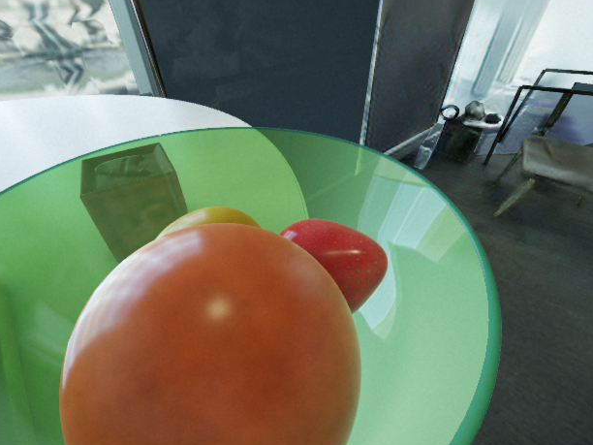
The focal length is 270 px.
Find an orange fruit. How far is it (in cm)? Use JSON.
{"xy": [265, 384], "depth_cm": 4.3}
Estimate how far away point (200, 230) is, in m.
0.06
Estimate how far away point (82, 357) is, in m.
0.05
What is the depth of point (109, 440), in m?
0.04
